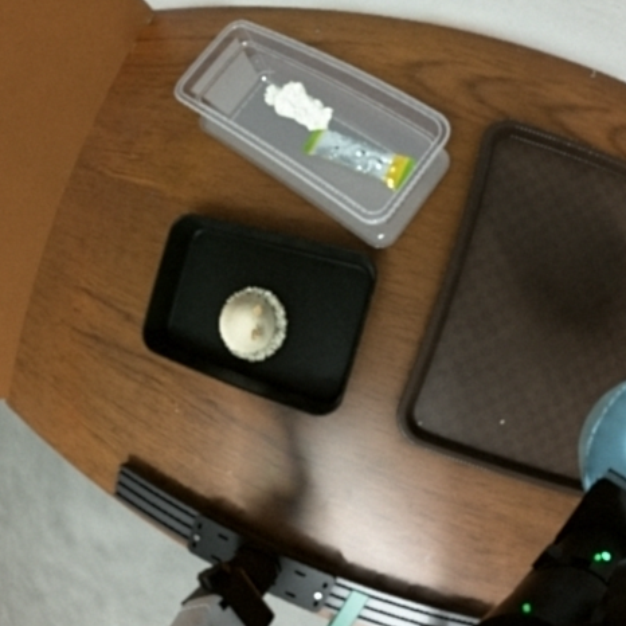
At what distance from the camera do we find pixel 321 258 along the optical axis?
49.4cm

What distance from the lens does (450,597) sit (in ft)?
1.408

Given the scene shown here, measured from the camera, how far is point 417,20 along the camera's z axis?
0.479 metres

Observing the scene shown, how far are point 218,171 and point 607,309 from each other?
0.543m

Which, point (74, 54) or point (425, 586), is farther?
point (74, 54)

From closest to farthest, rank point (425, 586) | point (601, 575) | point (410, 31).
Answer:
point (601, 575)
point (425, 586)
point (410, 31)

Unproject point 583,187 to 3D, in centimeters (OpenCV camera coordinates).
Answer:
(33.6, -14.7, 41.3)

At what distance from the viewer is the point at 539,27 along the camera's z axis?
0.388 m

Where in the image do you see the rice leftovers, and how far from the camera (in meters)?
(237, 308), 0.501 meters

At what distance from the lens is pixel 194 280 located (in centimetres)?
53.9

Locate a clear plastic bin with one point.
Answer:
(418,128)

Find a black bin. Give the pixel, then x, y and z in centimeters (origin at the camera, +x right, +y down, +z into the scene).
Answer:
(220, 249), at (-12.2, -8.4, 53.1)

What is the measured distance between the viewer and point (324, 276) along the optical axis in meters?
0.493

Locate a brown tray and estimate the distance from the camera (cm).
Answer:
(598, 289), 40.5 cm

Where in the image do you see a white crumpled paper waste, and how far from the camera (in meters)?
(296,101), 0.488 meters

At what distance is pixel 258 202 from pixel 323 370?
233 mm

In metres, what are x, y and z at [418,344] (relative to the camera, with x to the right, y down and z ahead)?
(0.122, 0.037, 0.463)

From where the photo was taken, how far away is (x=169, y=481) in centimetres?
53.8

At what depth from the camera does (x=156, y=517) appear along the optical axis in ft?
1.705

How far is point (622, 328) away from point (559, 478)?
19.2 centimetres

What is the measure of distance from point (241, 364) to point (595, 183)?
1.665ft

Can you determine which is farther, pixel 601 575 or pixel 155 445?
pixel 155 445
